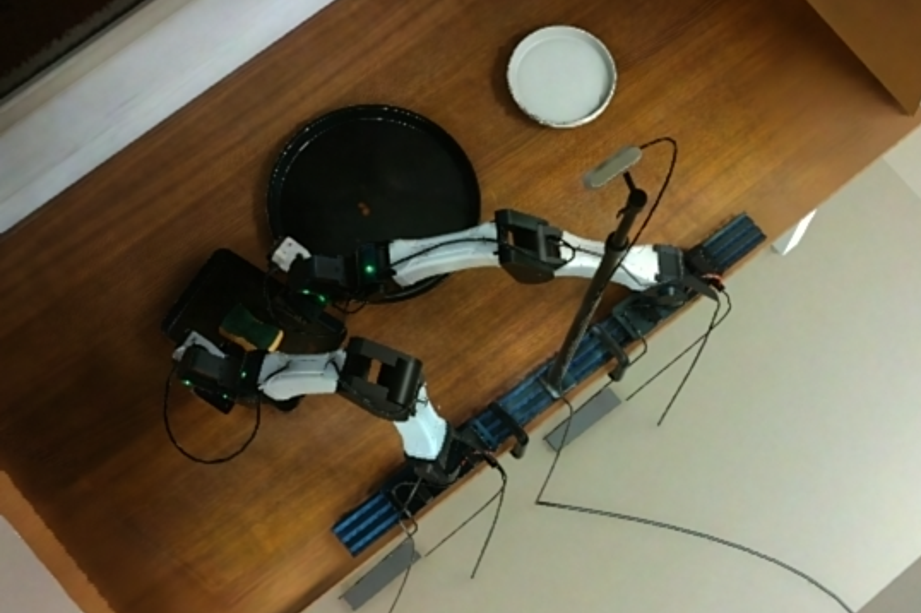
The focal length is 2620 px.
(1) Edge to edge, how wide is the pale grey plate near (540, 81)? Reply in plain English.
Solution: I'd estimate 0.18 m.
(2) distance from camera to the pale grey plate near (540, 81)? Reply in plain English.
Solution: Close to 4.52 m.
